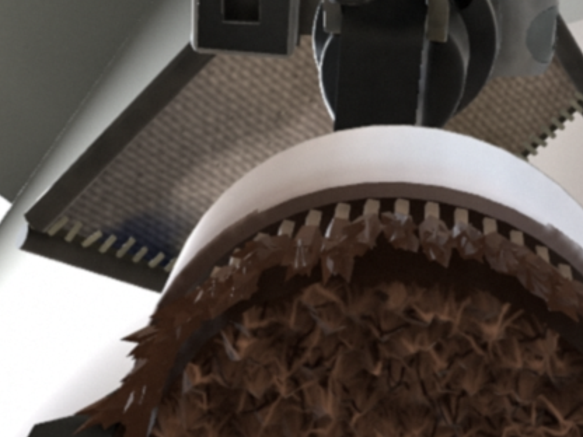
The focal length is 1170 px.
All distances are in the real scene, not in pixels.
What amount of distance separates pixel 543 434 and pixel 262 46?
0.328 metres

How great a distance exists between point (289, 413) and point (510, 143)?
126.3 cm

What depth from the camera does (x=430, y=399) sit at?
16.4 cm

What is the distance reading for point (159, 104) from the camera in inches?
46.57

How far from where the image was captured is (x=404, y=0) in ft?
1.096

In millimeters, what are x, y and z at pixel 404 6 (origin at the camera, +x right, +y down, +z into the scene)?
(32, -61, 333)

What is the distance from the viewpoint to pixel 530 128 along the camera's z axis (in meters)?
1.391

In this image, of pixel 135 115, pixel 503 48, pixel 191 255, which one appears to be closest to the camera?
pixel 191 255

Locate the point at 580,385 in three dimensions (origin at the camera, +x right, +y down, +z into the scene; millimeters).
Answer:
(40, 23, 161)

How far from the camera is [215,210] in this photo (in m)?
0.201

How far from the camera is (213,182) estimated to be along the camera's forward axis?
1289mm

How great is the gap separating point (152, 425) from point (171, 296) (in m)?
0.022

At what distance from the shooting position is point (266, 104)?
124.3 centimetres

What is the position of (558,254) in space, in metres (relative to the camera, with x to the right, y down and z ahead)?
(0.042, 0.006, 0.183)

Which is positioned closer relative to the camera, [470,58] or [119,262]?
[470,58]

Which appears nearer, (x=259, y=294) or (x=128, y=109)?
(x=259, y=294)

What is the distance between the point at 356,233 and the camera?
0.160 meters

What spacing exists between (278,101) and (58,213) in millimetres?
257

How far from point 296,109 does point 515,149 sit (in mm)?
305

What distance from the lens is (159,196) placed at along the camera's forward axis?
1.277 meters

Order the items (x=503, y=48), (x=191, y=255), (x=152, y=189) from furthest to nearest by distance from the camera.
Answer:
(x=152, y=189), (x=503, y=48), (x=191, y=255)

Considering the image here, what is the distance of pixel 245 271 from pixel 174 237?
45.72 inches

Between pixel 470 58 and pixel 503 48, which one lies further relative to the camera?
pixel 503 48
